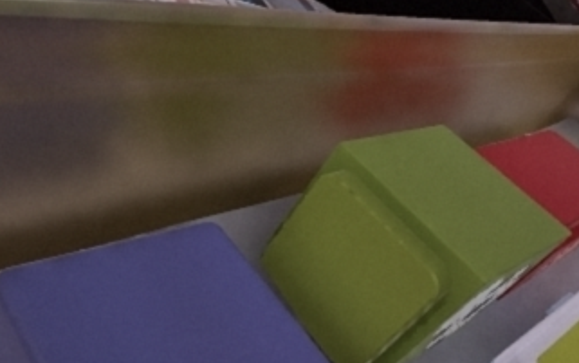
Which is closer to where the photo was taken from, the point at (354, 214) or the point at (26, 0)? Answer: point at (26, 0)
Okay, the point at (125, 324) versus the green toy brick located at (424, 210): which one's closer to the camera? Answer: point at (125, 324)
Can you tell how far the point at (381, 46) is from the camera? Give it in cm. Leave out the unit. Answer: 12.2
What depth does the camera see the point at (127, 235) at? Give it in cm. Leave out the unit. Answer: 11.0
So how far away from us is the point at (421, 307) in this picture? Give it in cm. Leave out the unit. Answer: 10.0
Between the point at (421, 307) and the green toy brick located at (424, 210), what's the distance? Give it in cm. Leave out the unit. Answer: 1.6
